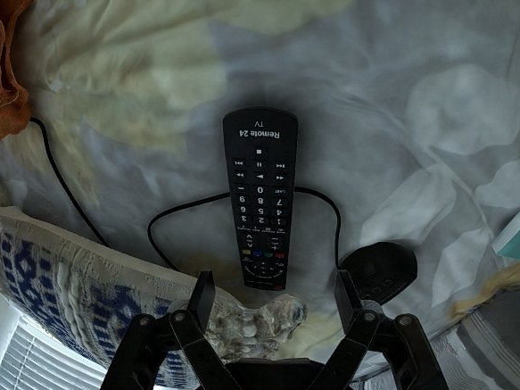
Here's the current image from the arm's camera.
Based on the wrist camera, what up or down move of the end effector aligns it with the point at column 265, row 47? Report lengths in centimetres. Roughly is fine. Spell it out.
Up fourteen centimetres.

Based on the wrist camera, what up or down move of the end effector aligns it with the black remote control? Report lengths in centimetres. Roughly is fine. Spell it out.
Up five centimetres.

Based on the wrist camera, what up or down move of the end effector aligns it with the point at column 53, row 62? Report lengths in centimetres. Roughly is fine. Spell it out.
Up seventeen centimetres.

Sideways adjustment for the point at column 172, row 263? Report lengths in centimetres. Roughly is fine. Spell it out.
Left thirteen centimetres.

Which way is the point at column 53, row 62, left or right of the gripper jaws?
Left.

